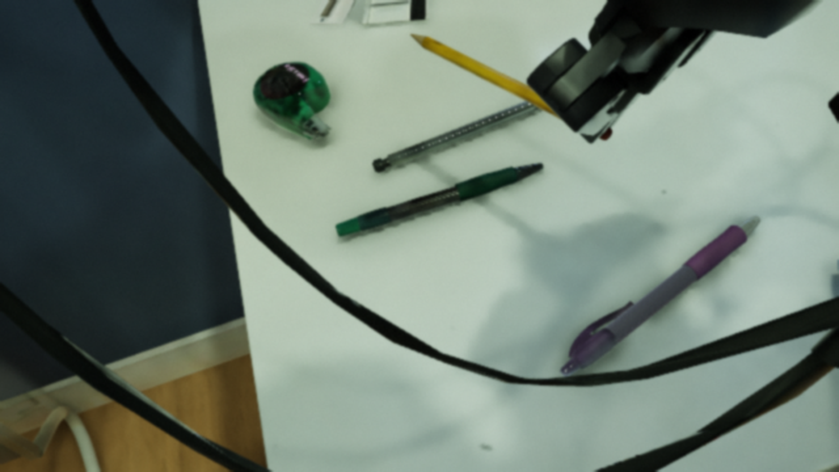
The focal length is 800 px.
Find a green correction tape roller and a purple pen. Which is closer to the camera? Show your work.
Green correction tape roller: pixel (295, 89), depth ~ 56.1 cm
Purple pen: pixel (711, 253), depth ~ 41.9 cm
Depths: 41.9 < 56.1
Closer: purple pen
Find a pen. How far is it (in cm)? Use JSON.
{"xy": [400, 156], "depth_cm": 51.8}
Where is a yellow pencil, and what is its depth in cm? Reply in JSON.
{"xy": [462, 59], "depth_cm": 43.9}
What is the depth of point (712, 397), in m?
0.379
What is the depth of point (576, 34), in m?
0.579
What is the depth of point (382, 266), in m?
0.471
